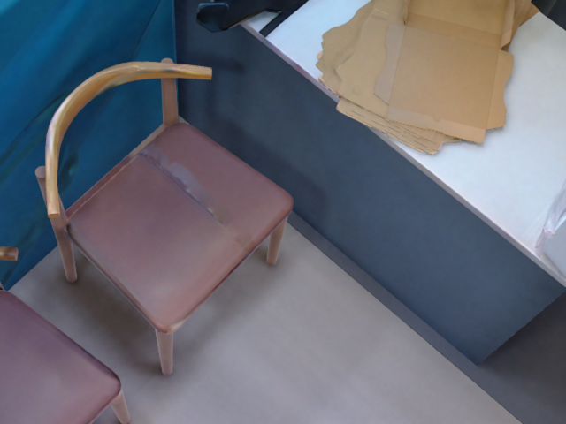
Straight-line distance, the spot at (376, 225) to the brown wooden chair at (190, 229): 0.56 metres.
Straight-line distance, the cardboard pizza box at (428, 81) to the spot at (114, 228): 0.87 metres.
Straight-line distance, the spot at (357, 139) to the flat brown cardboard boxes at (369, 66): 0.21 metres.
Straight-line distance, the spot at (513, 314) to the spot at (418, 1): 0.85 metres.
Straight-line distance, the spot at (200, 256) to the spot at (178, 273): 0.07 metres.
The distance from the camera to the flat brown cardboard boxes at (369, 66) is 2.15 metres.
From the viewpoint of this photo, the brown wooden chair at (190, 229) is 2.32 metres away.
